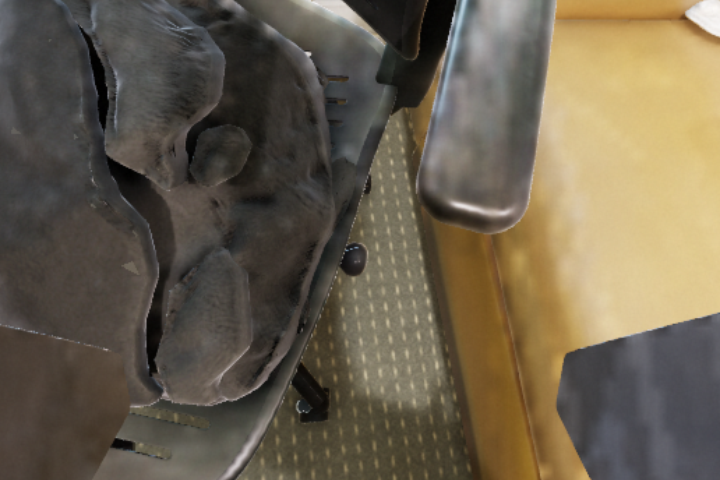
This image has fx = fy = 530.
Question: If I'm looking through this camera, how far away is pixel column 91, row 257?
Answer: 287 millimetres

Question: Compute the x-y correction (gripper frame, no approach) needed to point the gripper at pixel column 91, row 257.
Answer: 140 millimetres to the left, then 70 millimetres down

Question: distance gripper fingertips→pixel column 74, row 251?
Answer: 246 millimetres

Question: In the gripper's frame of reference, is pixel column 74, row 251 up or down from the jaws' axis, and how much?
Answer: 66 millimetres down

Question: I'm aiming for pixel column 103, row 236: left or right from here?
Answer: left

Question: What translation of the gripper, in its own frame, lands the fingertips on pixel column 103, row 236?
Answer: 133 millimetres to the left, then 59 millimetres down, then 188 millimetres forward

